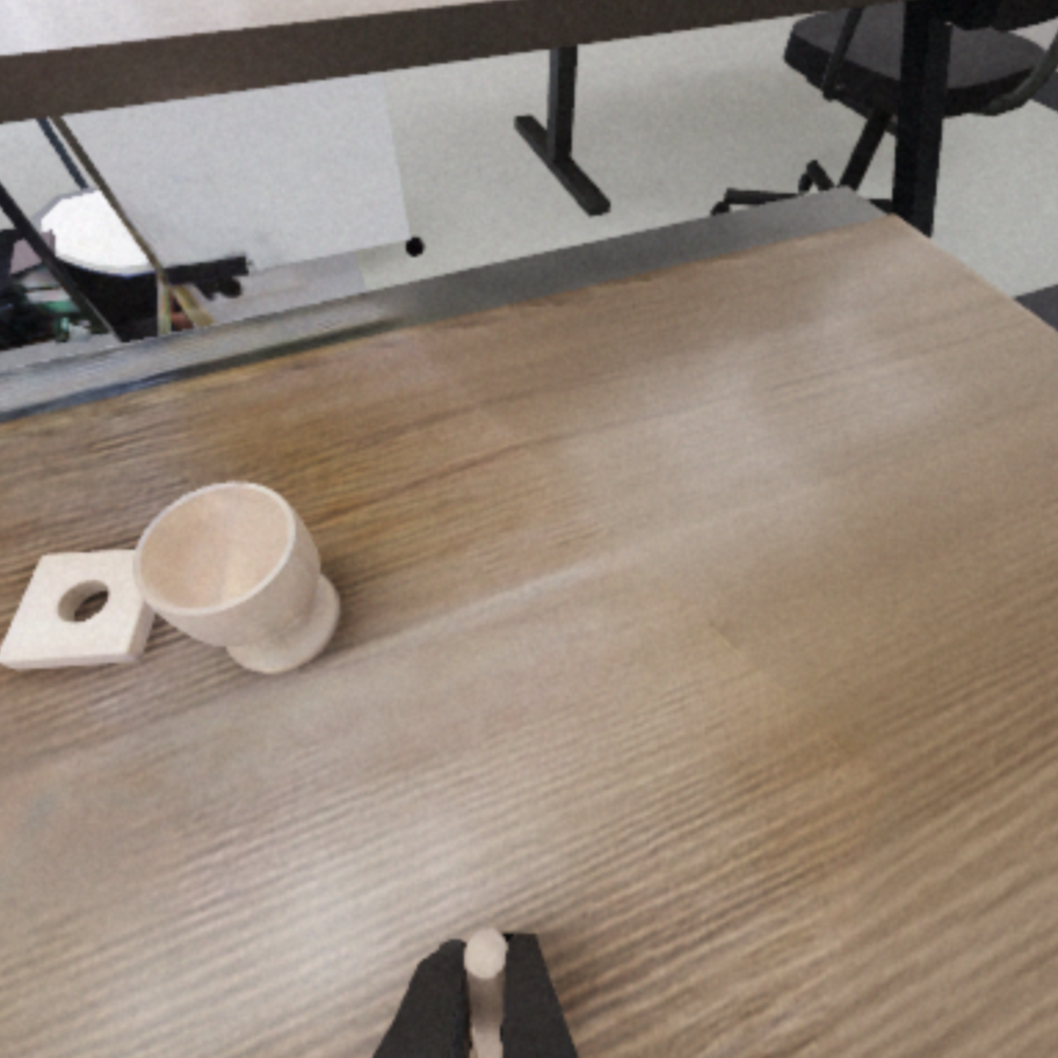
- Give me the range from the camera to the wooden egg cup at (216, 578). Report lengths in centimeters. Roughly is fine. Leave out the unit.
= 18
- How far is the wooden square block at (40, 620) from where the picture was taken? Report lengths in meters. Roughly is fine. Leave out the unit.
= 0.20
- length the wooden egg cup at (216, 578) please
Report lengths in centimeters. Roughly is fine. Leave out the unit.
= 7
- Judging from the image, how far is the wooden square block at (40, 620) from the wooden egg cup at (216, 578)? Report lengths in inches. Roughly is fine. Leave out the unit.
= 3
